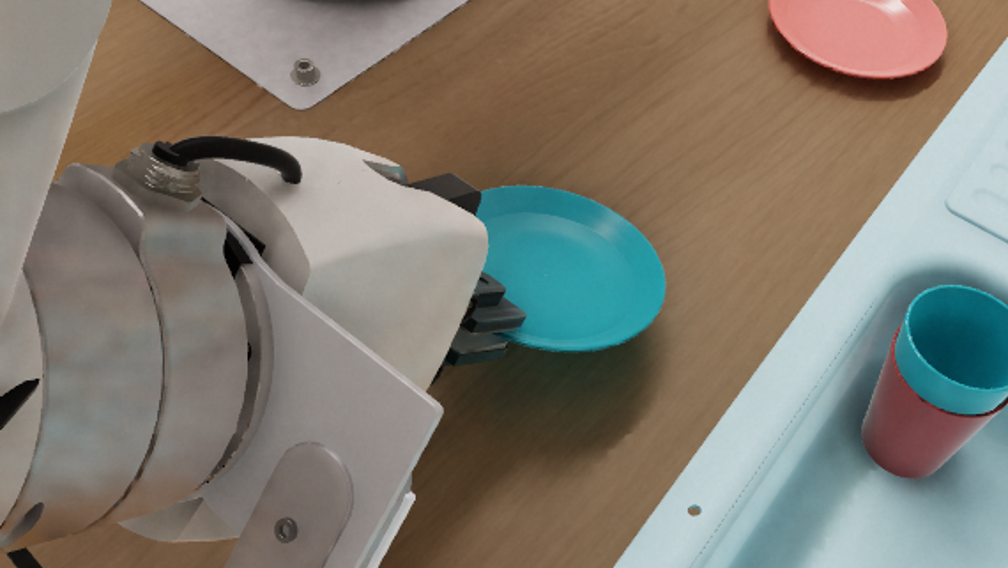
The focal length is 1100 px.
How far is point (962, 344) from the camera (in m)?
0.382
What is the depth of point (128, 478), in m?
0.226
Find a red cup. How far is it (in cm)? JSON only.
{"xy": [897, 446], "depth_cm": 38.2}
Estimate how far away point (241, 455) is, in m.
0.261
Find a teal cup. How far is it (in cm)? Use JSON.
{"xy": [989, 347], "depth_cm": 37.4}
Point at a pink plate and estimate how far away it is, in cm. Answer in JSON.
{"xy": [826, 23], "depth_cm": 61.5}
